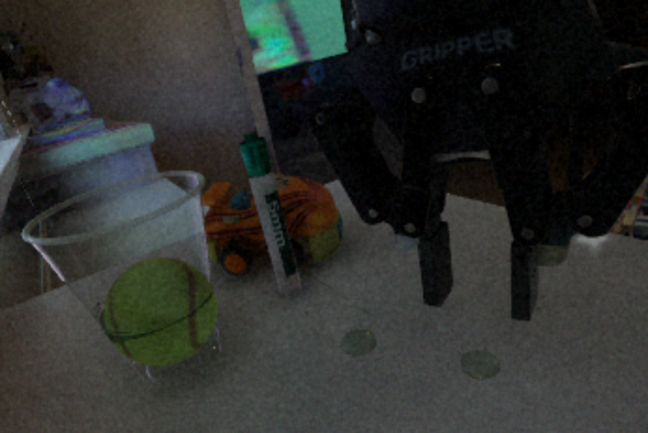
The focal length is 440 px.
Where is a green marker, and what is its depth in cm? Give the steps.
Location: (272, 227)
Edges: (250, 133), (290, 295)
Apparent size = √((290 − 250)² + (295 − 133)²) = 167 px
Real size ≈ 11.9 cm
Depth = focal length × real size ÷ apparent size = 440 × 11.9 ÷ 167 = 31.4 cm
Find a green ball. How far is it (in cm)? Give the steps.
Location: (145, 347)
Edges: (132, 357), (217, 314)
Apparent size = √((217 − 132)² + (357 − 314)²) = 95 px
Real size ≈ 5.1 cm
Depth = focal length × real size ÷ apparent size = 440 × 5.1 ÷ 95 = 23.6 cm
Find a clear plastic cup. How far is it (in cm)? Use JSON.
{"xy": [135, 268], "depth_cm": 21.3}
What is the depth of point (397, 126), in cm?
18.0
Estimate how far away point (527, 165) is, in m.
0.154
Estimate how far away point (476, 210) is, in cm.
39.4
